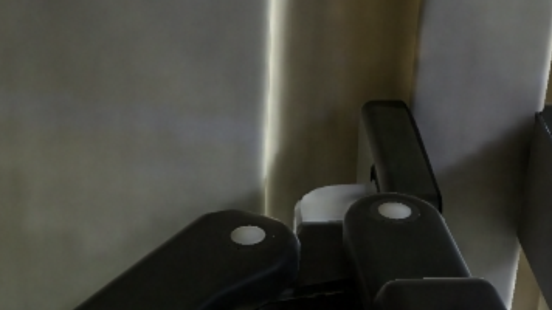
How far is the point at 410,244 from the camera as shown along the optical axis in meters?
0.120

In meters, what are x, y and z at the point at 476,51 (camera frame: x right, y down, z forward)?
(0.030, -0.015, 0.160)

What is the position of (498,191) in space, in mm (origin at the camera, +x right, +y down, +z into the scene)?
(36, 6, 170)

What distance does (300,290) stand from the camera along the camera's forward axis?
122mm

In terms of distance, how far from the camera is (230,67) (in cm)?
16.0

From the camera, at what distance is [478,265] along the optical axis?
17.5 cm

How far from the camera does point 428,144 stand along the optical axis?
16.6 cm

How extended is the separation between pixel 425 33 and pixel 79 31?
0.052 metres

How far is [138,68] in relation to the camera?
159 mm

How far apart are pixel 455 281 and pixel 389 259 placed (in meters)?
0.012

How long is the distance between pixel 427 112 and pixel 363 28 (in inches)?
0.69

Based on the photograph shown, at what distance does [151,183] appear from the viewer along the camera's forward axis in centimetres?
16.7

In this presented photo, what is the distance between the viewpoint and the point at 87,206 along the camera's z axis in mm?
169

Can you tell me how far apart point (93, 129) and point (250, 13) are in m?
0.031

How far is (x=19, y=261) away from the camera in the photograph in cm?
17.2

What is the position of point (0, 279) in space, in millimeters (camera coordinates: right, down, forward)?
(-46, 21, 173)

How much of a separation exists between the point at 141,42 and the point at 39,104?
0.75 inches
